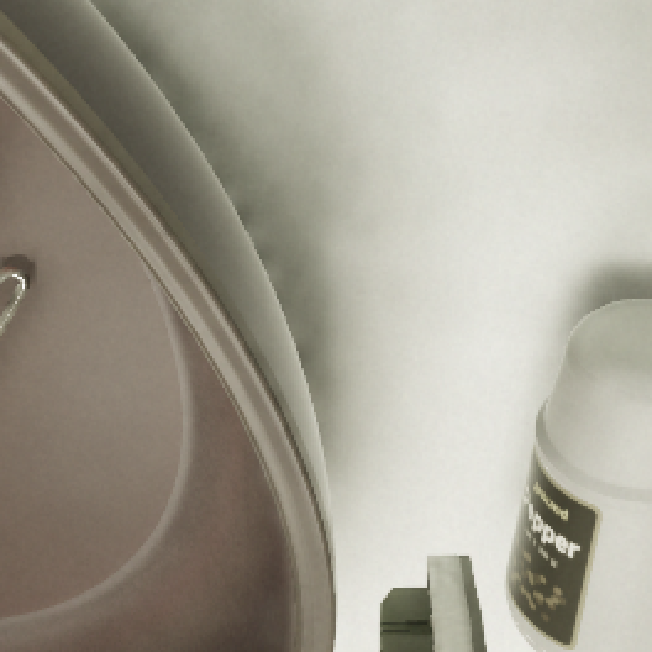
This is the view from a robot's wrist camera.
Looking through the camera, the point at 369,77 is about 186 mm away.
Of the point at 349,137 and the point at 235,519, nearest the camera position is the point at 349,137.
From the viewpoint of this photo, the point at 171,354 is 228 mm away.
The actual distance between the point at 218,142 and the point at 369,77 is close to 31 mm.
